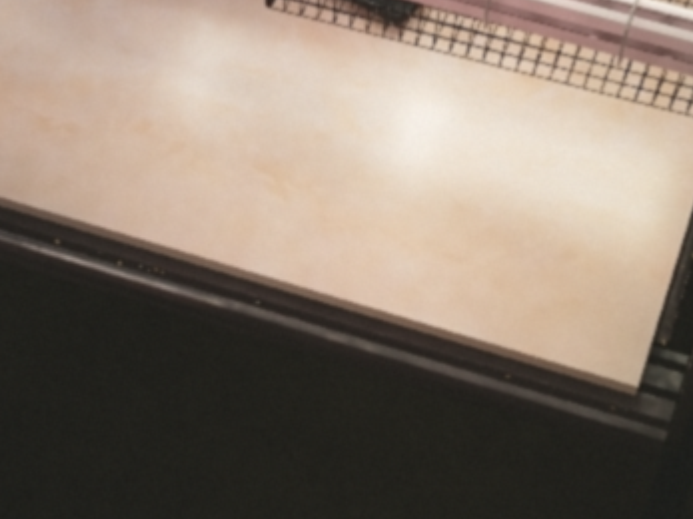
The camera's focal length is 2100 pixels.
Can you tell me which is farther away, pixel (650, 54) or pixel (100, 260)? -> pixel (100, 260)
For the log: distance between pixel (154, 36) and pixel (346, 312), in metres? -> 0.3
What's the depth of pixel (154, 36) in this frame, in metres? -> 1.9
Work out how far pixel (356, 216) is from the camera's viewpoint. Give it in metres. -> 1.8
